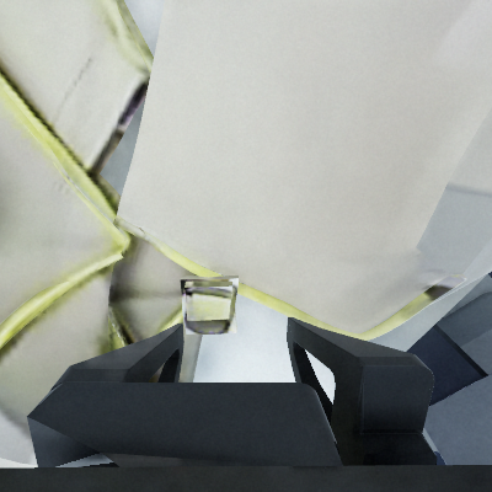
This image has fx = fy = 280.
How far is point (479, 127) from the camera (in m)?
0.126
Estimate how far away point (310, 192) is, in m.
0.164
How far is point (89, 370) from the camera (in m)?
0.076
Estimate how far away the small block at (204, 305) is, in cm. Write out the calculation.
Real span ≈ 4.2 cm
Endpoints: (182, 305), (234, 305)
Span in pixels = 234 - 182 = 52 px
Distance = focal length × real span / span in pixels = 280 × 4.2 / 52 = 22.6 cm
